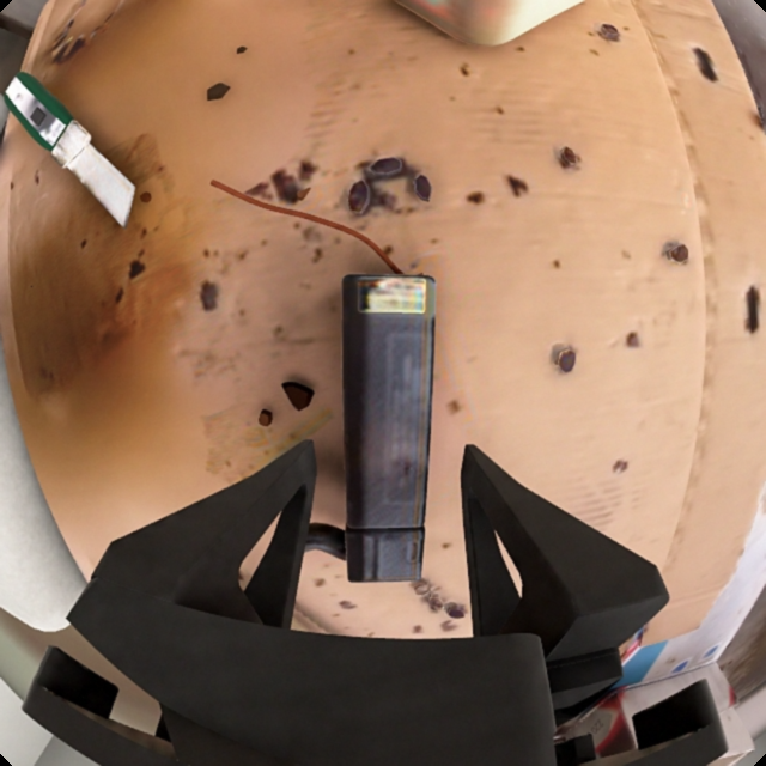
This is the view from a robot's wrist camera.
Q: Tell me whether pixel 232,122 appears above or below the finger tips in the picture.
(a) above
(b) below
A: a
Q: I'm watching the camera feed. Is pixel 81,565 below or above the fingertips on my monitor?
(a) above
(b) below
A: b
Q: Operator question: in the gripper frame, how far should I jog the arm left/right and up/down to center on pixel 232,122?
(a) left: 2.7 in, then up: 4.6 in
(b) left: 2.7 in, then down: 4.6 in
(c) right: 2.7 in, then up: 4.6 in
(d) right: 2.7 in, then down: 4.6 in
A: a
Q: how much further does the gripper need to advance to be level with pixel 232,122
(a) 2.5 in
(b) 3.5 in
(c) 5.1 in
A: a
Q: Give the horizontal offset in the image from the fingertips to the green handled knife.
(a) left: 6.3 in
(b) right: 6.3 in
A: a
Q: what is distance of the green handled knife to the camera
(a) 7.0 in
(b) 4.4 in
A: b
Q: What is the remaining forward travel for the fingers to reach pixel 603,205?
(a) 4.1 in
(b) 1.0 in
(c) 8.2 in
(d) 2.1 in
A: d
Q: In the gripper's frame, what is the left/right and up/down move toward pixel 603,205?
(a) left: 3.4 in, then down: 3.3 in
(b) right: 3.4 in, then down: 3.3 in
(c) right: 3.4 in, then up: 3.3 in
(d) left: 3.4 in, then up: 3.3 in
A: c
